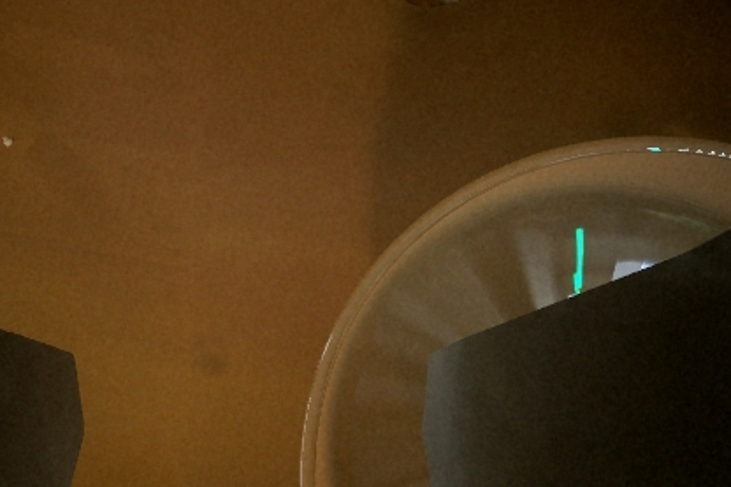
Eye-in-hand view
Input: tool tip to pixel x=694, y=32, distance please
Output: 0.146 m
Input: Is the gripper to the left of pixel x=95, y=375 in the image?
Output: no
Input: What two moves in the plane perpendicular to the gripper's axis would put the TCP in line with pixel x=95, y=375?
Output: left: 0.041 m, down: 0.073 m
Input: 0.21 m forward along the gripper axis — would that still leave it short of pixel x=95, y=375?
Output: no
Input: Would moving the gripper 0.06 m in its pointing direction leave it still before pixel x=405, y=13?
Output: yes
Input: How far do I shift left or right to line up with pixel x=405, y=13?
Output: right: 0.032 m
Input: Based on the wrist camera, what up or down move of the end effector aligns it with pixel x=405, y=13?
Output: up: 0.002 m
